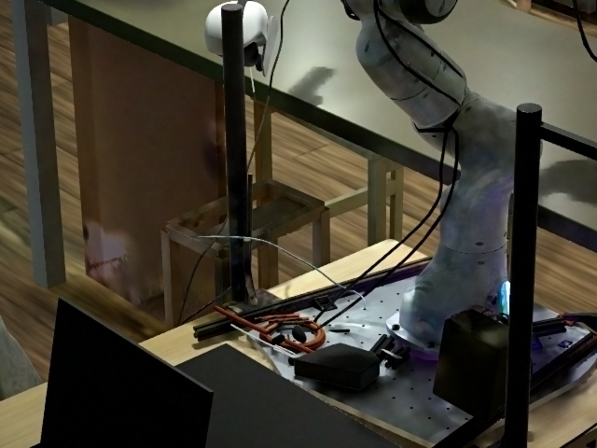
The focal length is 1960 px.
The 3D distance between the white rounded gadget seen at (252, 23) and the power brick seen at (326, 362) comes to 0.6m.
